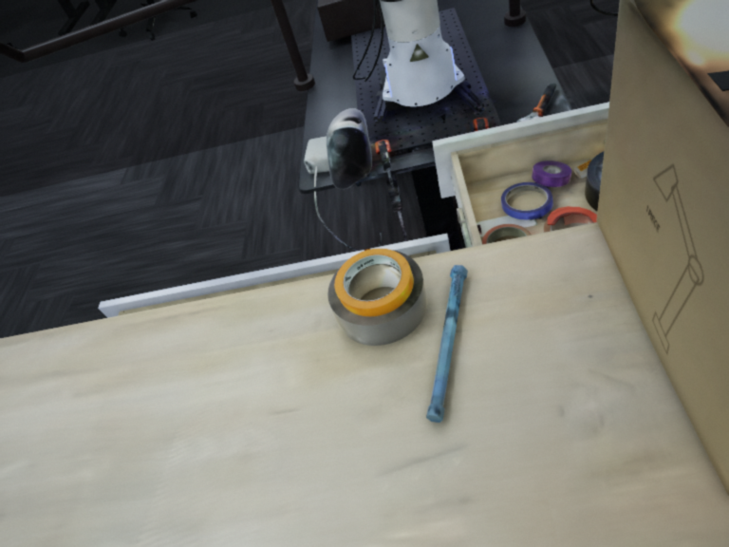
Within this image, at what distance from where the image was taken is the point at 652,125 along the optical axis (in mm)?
545

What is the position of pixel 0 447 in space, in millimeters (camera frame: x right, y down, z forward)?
(-509, 243, 761)

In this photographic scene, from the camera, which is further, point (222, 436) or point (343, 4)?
point (343, 4)

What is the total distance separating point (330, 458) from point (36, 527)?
1.232 ft

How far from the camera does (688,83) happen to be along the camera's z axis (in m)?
0.460

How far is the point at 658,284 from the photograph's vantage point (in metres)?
0.596

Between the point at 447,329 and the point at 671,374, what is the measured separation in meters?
0.256

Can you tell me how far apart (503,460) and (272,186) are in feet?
6.846

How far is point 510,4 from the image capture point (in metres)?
1.401

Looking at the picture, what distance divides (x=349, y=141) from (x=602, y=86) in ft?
6.026

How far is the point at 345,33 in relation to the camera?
1.579 metres

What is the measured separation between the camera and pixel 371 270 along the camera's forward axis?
2.521 feet

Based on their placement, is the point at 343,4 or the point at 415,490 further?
the point at 343,4

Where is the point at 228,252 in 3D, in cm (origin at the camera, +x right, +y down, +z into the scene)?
(-56.8, -8.9, 227.1)

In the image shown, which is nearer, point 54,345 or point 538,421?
point 538,421

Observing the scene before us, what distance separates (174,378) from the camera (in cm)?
77.3

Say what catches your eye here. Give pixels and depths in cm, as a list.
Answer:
- orange tape roll (373,308): 68.6 cm
- blue rod (449,337): 69.2 cm
- adjustable wrench (552,88): 117.7 cm
- purple tape roll (545,171): 105.5 cm
- blue tape roll (523,216): 101.5 cm
- grey tape roll (409,319): 71.1 cm

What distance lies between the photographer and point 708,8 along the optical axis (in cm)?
48.5
